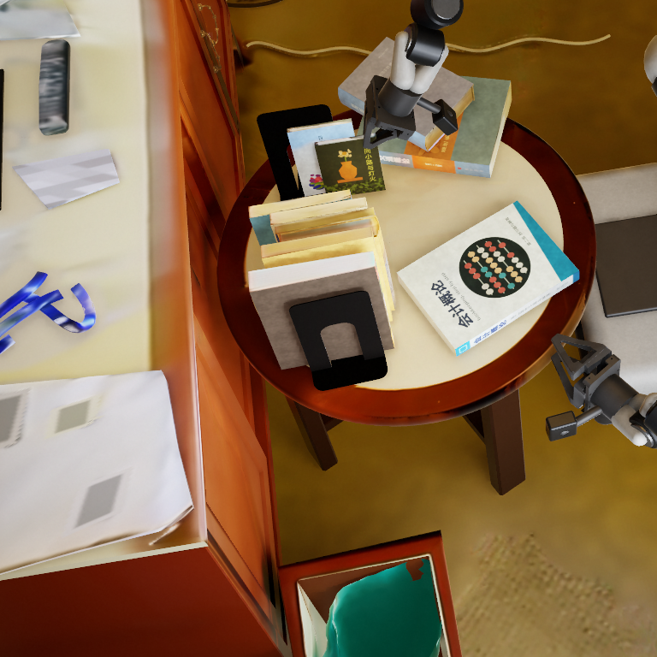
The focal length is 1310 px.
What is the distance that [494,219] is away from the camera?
2079 millimetres

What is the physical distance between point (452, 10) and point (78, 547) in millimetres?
934

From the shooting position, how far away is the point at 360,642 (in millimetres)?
2208

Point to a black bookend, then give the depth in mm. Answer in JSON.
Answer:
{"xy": [320, 364], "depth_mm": 2008}

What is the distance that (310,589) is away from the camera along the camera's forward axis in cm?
210.2

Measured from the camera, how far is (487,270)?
2.035 meters

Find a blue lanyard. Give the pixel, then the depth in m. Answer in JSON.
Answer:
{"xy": [90, 313], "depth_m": 1.786}

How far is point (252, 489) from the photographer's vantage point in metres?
2.149

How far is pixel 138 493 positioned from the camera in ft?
5.359

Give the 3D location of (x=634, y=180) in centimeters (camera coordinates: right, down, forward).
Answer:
(57.9, -28.1, 247.1)

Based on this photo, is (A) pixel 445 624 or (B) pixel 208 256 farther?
(B) pixel 208 256

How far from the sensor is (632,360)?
2288 mm

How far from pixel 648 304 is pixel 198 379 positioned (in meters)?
0.899

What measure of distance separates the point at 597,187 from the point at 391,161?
49.8 centimetres

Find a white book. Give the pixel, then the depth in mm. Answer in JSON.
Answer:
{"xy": [466, 311], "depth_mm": 2006}

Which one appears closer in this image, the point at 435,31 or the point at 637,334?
the point at 435,31

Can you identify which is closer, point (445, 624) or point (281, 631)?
point (445, 624)

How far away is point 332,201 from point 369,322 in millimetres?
185

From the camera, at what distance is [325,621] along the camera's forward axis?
7.308 feet

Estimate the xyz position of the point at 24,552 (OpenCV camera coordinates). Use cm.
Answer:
(-37.8, 27.8, 162.3)
